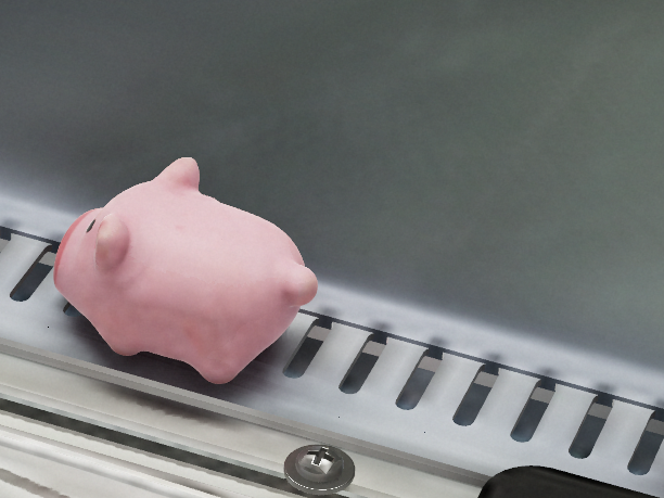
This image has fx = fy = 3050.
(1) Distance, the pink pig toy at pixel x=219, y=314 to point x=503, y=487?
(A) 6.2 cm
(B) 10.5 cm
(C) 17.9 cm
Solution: A
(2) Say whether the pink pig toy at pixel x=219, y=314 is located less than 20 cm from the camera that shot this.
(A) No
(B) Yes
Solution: A
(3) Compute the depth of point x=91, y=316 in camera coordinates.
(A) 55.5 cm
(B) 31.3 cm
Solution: A
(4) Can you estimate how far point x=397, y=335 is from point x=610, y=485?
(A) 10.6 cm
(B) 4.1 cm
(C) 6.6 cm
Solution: C
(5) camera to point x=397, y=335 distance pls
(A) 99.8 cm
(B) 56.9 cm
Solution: B
